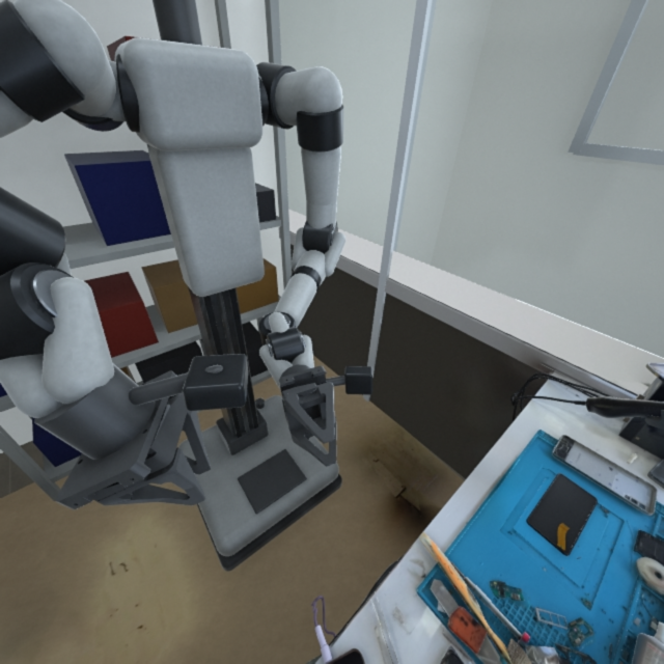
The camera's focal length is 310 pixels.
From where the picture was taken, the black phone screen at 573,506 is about 0.577 m away.
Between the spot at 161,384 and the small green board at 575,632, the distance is 0.639 m.
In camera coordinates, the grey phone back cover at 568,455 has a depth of 0.659 m.
